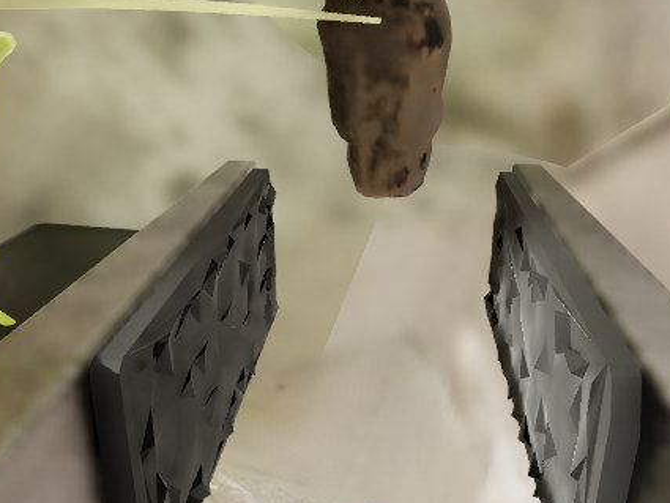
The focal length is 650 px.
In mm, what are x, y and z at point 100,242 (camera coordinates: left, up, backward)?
(50, 2, -143)

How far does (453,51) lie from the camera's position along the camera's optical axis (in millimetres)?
122

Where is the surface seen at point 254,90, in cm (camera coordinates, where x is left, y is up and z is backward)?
(1.6, 3.3, -13.3)

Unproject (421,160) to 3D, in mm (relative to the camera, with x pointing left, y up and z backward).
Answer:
(-15, 16, -112)

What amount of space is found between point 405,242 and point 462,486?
0.172ft

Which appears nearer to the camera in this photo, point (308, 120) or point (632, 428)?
point (632, 428)

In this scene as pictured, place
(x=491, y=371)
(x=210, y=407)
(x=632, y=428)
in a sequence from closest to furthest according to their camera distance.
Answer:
1. (x=632, y=428)
2. (x=210, y=407)
3. (x=491, y=371)

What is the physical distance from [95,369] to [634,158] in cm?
8.9

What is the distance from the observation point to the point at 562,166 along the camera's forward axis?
0.395ft

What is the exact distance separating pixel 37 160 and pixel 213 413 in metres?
0.105

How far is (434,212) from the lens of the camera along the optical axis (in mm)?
140

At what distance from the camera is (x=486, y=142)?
4.97 inches

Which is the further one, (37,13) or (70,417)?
(37,13)

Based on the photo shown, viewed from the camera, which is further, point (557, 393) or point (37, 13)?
point (37, 13)

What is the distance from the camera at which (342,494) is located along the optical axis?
178 millimetres

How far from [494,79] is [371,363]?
0.074m

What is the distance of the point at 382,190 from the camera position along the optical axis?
0.385 ft

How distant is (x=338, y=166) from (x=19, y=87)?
6.8 centimetres

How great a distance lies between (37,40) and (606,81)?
0.110 metres

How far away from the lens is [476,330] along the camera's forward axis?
0.138m

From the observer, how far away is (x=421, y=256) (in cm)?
14.5

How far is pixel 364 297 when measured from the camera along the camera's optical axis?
152 millimetres

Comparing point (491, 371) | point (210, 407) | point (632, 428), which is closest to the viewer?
point (632, 428)
